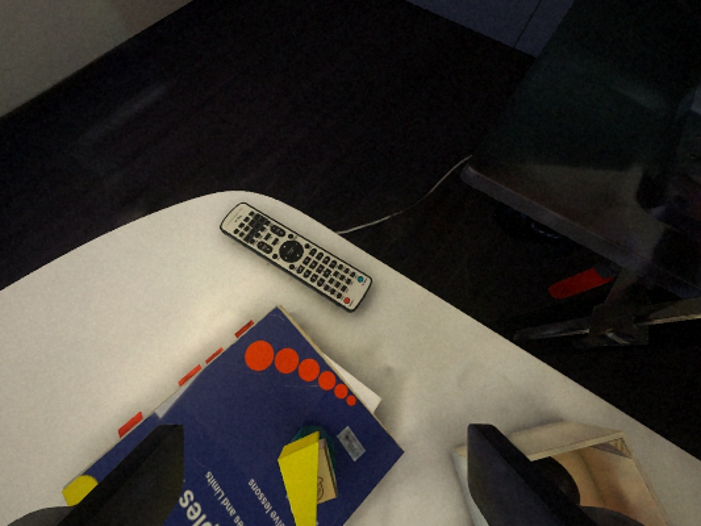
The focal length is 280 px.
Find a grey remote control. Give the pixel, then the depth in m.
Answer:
(347, 292), 0.328 m

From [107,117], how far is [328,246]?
1745mm

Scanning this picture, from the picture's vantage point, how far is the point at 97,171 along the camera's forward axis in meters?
1.227

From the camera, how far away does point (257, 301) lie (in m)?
0.335

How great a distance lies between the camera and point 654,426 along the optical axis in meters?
1.059

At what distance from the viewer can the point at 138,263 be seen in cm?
33.8

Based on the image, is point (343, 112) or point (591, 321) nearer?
point (591, 321)

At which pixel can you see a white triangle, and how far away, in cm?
(358,385), 27.5 cm

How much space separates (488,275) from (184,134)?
1.577 m

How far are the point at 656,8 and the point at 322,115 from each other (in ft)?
4.322

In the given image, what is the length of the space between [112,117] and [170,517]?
1852 mm

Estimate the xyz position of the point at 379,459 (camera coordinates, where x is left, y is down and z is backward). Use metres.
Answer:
(-0.023, 0.175, -0.253)

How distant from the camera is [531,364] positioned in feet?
1.117

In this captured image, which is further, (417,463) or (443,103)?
(443,103)

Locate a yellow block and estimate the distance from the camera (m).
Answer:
(300, 476), 0.160 m

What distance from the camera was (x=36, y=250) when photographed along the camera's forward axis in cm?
106.2

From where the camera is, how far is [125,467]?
60 mm

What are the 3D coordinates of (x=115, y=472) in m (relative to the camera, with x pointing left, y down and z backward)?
(0.053, 0.047, -0.058)

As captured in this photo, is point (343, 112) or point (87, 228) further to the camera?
point (343, 112)

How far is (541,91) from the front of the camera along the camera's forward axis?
29.0 cm
